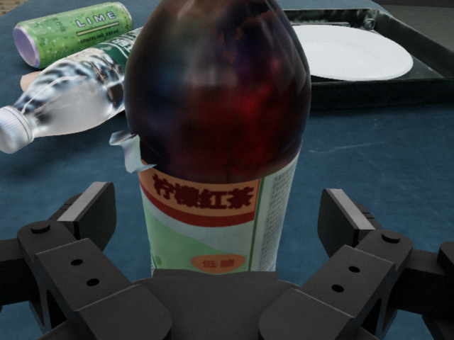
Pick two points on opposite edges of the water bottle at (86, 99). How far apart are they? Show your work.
True size ≈ 6.3 cm
Edges: (69, 55), (97, 125)
Size in pixels = sqrt((97 - 69)^2 + (125 - 55)^2) = 75 px
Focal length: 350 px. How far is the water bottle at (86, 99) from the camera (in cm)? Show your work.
Distance = focal length * true size / size in pixels = 350 * 6.3 / 75 = 29.4 cm
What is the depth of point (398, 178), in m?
0.30
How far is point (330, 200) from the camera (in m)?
0.13
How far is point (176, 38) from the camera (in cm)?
9.8
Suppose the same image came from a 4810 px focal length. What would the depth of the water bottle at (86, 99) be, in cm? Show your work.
Distance = focal length * true size / size in pixels = 4810 * 6.3 / 75 = 404.0 cm
